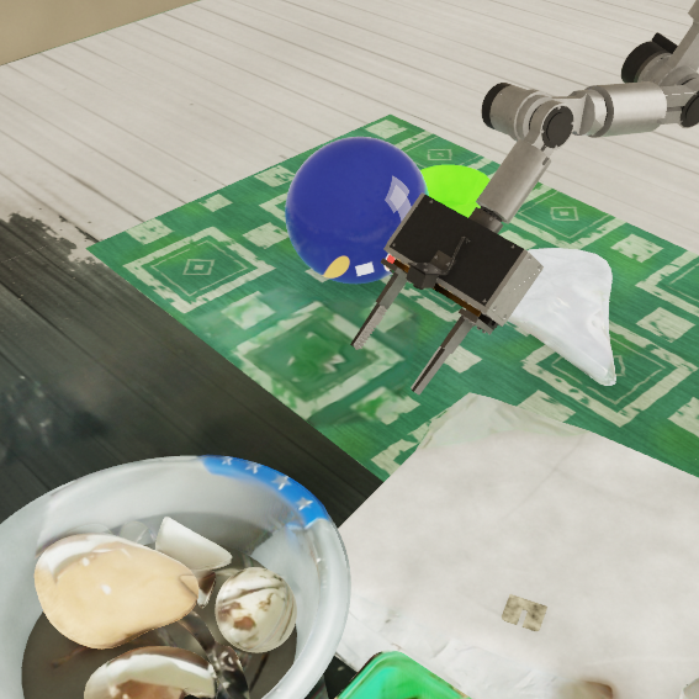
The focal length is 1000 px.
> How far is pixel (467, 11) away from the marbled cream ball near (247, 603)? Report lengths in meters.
2.00m
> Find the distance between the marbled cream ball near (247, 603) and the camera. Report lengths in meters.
1.02m
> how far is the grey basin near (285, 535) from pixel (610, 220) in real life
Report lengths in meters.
0.98m
